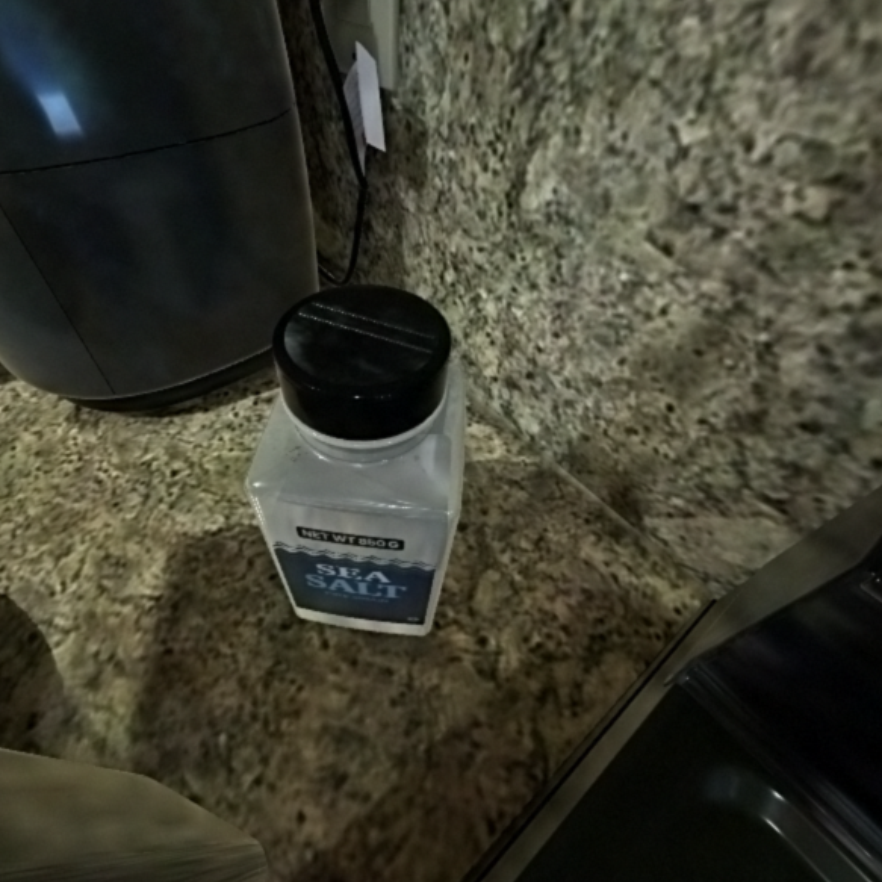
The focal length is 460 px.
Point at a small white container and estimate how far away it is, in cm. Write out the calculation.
Pixel: (359, 500)
Endpoints: (245, 491), (461, 500)
Size in the image = sqrt((461 - 245)^2 + (500 - 491)^2) = 216 px
Physical size ≈ 7.0 cm
Depth = focal length * physical size / size in the image = 460 * 7.0 / 216 = 14.9 cm
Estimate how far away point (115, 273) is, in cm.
25.3
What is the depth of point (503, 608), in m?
0.25
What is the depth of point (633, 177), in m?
0.19
